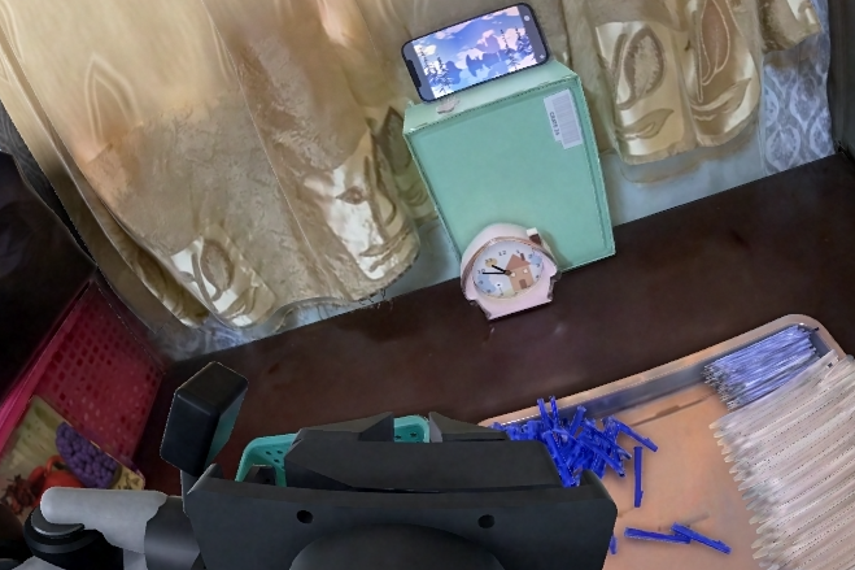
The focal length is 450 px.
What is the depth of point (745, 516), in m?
0.26
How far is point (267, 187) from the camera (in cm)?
57.2
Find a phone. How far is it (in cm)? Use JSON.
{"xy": [445, 60], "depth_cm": 48.7}
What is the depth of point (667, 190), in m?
0.63
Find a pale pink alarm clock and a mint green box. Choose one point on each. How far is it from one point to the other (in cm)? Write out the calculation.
Pale pink alarm clock: pixel (515, 278), depth ≈ 52.9 cm
Mint green box: pixel (471, 165), depth ≈ 49.3 cm
Offset across the image ≈ 13.8 cm
Depth offset = 52.9 - 49.3 = 3.6 cm
Straight-line distance = √(offset across the image² + depth offset²) = √(13.8² + 3.6²) = 14.3 cm
